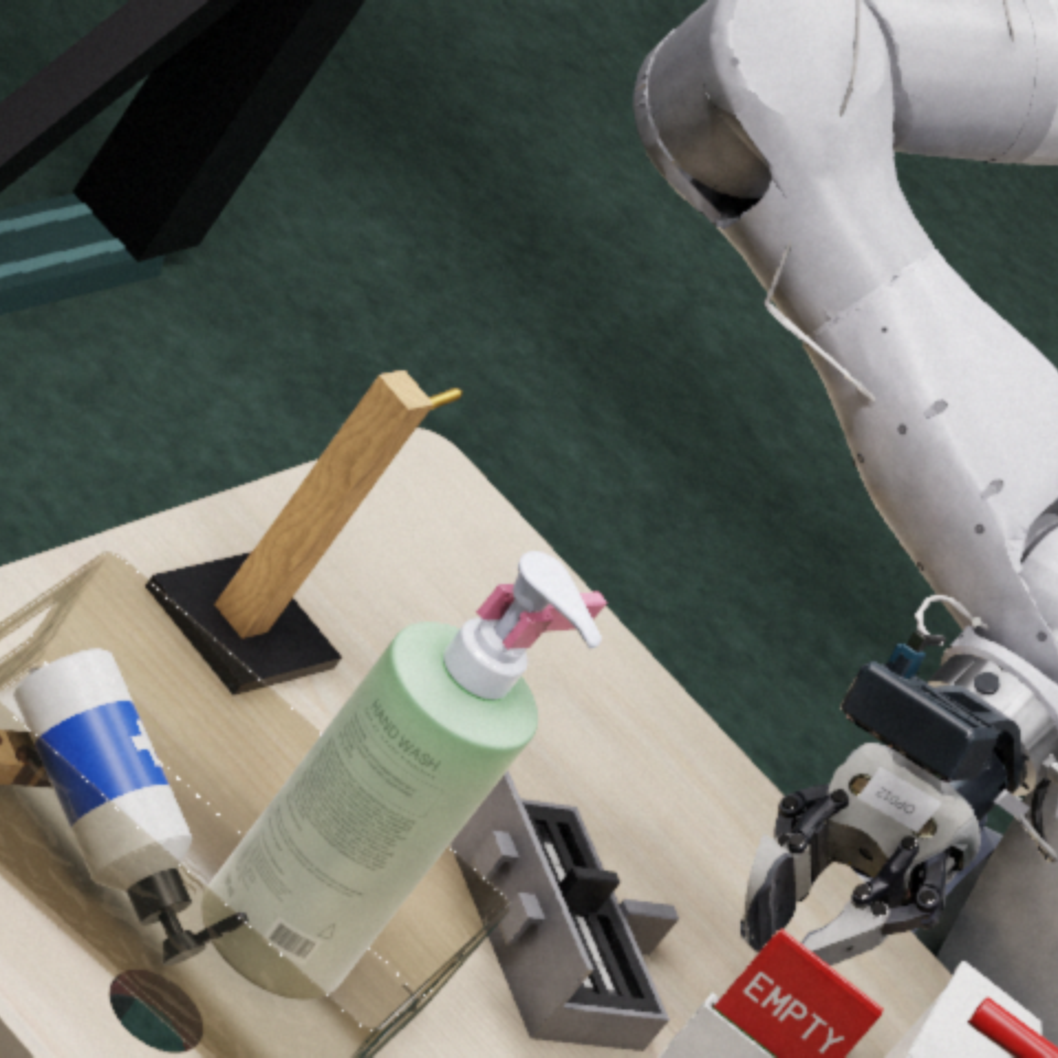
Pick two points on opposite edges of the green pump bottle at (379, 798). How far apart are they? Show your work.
Real span ≈ 7.7 cm
Edges: (312, 747), (445, 850)
Span in the image = √((445 - 312)² + (850 - 747)²) = 168 px
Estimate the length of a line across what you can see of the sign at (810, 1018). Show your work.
Real span ≈ 6.0 cm
Edges: (746, 967), (850, 1050)
Span in the image = √((850 - 746)² + (1050 - 967)²) = 133 px
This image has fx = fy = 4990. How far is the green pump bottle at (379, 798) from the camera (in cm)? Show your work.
Distance = focal length × real span / span in the image = 4990 × 7.7 / 168 = 228.7 cm
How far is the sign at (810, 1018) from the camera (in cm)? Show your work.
Distance = focal length × real span / span in the image = 4990 × 6.0 / 133 = 225.1 cm
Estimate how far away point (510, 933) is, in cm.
243.9
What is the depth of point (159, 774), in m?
2.32
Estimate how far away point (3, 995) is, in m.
2.24
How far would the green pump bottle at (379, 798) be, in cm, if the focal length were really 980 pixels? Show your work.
Distance = focal length × real span / span in the image = 980 × 7.7 / 168 = 44.9 cm
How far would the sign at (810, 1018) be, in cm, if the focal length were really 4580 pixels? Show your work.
Distance = focal length × real span / span in the image = 4580 × 6.0 / 133 = 206.6 cm
